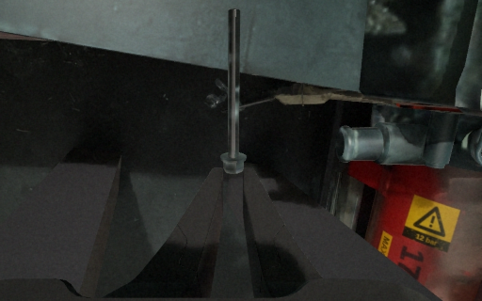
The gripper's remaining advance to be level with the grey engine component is 2.8 inches.
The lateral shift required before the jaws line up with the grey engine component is 4.7 inches right.
